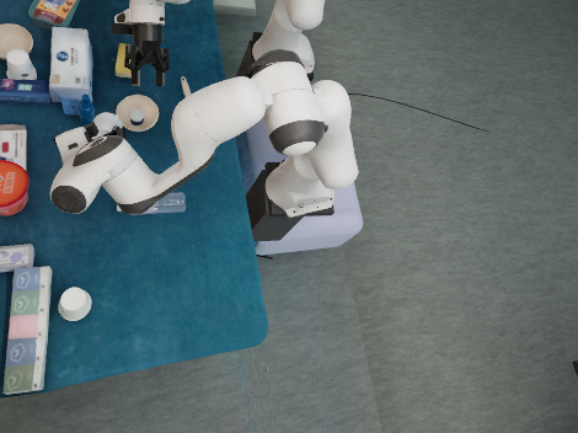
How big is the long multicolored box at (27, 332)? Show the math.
Actual size: about 27.6 cm
Endpoints: (23, 392), (33, 267)
Size in pixels = sqrt((33 - 23)^2 + (392 - 267)^2) = 125 px
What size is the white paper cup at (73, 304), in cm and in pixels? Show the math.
Actual size: about 7.8 cm
Endpoints: (59, 304), (91, 304)
Size in pixels = 91 - 59 = 32 px
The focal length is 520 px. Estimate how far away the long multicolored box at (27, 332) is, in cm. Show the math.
Depth = focal length * actual size / size in pixels = 520 * 27.6 / 125 = 114.8 cm
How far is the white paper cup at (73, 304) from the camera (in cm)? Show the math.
Depth = focal length * actual size / size in pixels = 520 * 7.8 / 32 = 126.8 cm
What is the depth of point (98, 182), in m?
1.054
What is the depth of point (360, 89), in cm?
292.3
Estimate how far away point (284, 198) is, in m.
1.553
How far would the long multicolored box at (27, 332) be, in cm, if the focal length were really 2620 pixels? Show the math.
Depth = focal length * actual size / size in pixels = 2620 * 27.6 / 125 = 578.5 cm
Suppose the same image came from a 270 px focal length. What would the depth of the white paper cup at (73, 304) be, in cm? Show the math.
Depth = focal length * actual size / size in pixels = 270 * 7.8 / 32 = 65.8 cm
